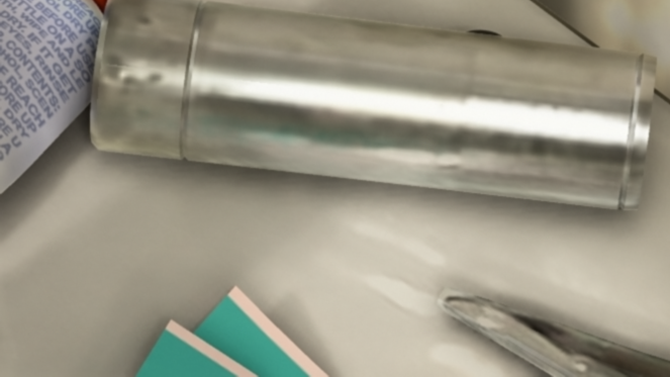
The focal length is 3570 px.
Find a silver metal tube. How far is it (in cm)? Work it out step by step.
Pixel: (493, 92)
Edges: (94, 67), (648, 130)
Span in pixels = √((648 − 94)² + (130 − 67)²) = 558 px
Physical span ≈ 8.1 cm
Distance from the camera = focal length × physical span ÷ span in pixels = 3570 × 8.1 ÷ 558 = 51.8 cm
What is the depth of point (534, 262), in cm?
52.5
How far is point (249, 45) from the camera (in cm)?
51.8
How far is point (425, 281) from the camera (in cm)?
52.1
